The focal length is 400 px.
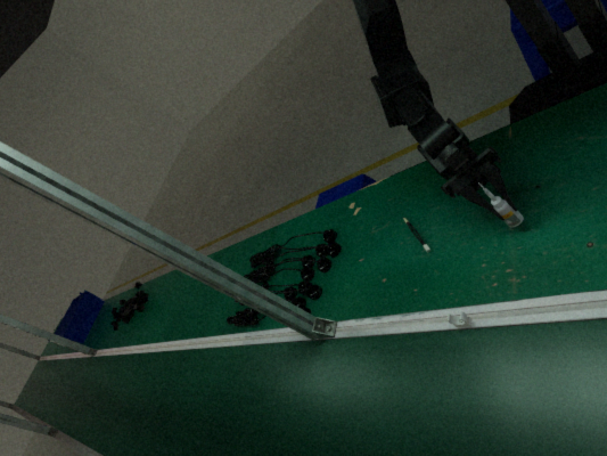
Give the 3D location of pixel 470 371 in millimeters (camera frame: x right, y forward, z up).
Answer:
(264, 652, -226)

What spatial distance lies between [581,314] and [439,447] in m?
0.283

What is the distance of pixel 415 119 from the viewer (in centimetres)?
78.0

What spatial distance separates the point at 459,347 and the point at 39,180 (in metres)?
0.738

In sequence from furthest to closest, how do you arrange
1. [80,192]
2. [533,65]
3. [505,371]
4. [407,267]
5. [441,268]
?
[533,65] → [407,267] → [441,268] → [80,192] → [505,371]

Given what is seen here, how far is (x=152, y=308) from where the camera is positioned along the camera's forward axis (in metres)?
1.999

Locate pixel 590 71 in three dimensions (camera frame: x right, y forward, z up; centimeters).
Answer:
(94.0, 137.3, 51.3)

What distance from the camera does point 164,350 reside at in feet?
5.257

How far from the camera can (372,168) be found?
2521 millimetres

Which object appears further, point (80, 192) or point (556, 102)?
point (556, 102)

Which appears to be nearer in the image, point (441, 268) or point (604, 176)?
point (604, 176)

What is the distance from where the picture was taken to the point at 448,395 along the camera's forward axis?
2.163ft

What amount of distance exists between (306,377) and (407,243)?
0.377m

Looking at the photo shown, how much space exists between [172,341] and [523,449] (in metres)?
1.329

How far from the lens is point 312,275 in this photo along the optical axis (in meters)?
1.103

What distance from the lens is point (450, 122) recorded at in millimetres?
729

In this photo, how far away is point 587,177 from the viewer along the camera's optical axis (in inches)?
26.47
